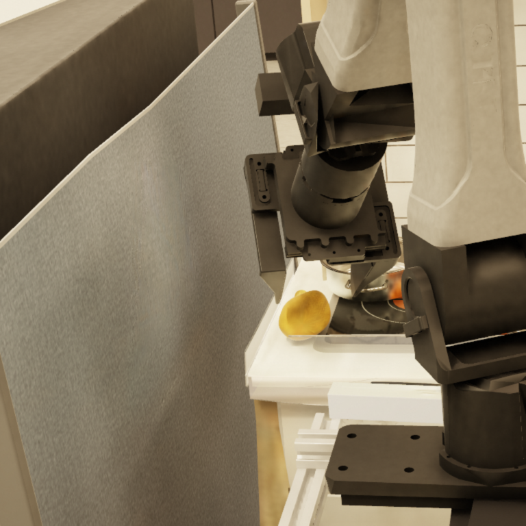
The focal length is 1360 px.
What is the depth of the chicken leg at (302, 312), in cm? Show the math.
Real span: about 4.4 cm
Edge pixels: (280, 314), (330, 310)
Apparent span = sqrt((330 - 280)^2 + (314 - 310)^2) = 50 px
Depth = focal length * real span / apparent span = 1360 * 4.4 / 50 = 119.7 cm
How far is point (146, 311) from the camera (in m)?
1.358
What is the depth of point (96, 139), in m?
1.386
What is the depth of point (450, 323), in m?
0.771
